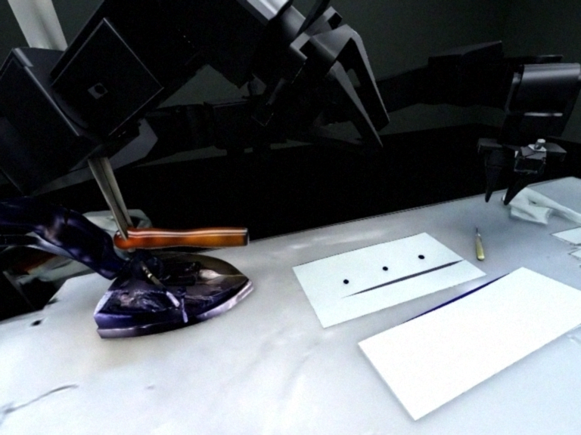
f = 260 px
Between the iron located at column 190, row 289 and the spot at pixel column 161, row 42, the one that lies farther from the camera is the iron located at column 190, row 289.
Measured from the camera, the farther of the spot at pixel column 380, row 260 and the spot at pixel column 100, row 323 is the spot at pixel column 380, row 260.
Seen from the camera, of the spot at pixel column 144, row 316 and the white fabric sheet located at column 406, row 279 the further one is the white fabric sheet located at column 406, row 279.
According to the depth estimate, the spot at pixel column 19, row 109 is 10.7 inches from the camera.
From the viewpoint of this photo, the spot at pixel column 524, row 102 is 14.6 inches away.
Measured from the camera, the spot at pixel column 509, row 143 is 15.7 inches away.
